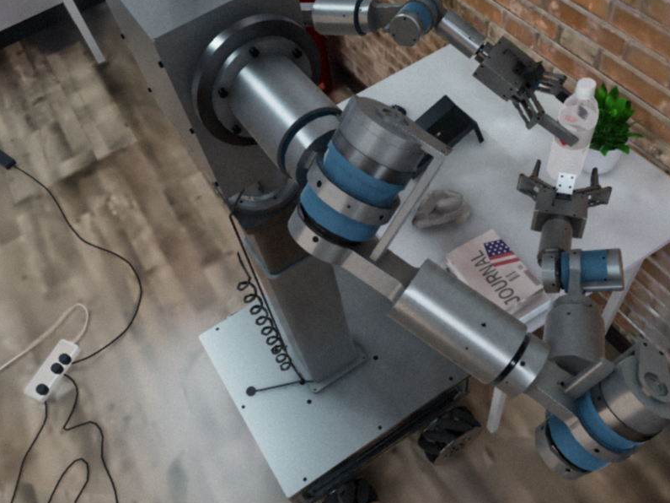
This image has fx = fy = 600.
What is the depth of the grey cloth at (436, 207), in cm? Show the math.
Real size ≈ 11.9 cm
Opposite edges: (417, 209), (468, 204)
Apparent size = √((468 - 417)² + (209 - 204)²) = 51 px
Depth = focal length × real size / apparent size = 600 × 11.9 / 51 = 140.0 cm
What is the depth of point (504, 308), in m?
1.150
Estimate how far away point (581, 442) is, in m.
0.572
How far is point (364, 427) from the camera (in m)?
1.560
